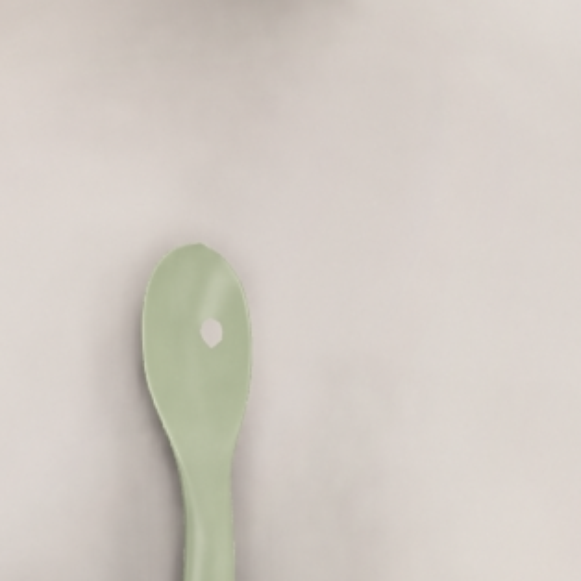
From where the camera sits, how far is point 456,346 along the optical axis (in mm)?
197

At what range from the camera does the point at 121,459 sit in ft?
0.51

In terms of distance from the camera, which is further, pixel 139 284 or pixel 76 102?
pixel 76 102

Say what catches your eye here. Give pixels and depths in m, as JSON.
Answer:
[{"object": "light green spoon", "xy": [217, 396], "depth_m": 0.167}]

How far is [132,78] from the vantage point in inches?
8.42

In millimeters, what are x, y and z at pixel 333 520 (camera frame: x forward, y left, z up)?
(163, -16, -70)

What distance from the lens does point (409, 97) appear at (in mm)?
244

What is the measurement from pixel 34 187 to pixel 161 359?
0.269 ft

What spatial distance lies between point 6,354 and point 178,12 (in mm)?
175

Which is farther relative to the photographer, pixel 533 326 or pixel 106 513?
pixel 533 326

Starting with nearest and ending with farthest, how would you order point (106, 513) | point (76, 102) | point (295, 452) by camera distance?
point (106, 513) → point (295, 452) → point (76, 102)

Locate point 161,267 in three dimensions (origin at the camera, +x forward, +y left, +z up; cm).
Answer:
(16.9, 4.0, 0.7)

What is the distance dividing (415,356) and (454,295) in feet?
0.10

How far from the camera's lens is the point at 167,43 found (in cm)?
22.6

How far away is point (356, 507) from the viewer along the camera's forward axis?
0.17 metres

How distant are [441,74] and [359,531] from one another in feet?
0.68

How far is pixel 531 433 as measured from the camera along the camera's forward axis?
19.2cm

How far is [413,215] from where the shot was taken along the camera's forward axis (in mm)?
216
